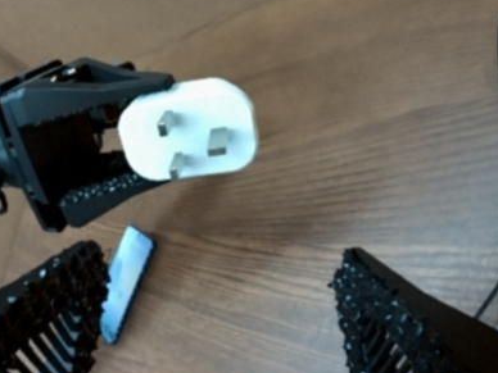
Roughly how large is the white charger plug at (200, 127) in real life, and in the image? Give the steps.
Actual size ≈ 6.8 cm
Endpoints: (122, 141), (256, 118)
Apparent size = √((256 - 122)² + (141 - 118)²) = 136 px
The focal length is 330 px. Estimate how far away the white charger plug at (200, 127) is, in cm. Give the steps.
Distance from the camera = focal length × actual size / apparent size = 330 × 6.8 / 136 = 16.5 cm
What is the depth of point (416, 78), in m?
0.272
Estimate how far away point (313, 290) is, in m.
0.249
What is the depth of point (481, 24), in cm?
24.3
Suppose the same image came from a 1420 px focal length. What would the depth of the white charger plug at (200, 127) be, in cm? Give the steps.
Distance from the camera = focal length × actual size / apparent size = 1420 × 6.8 / 136 = 71.0 cm
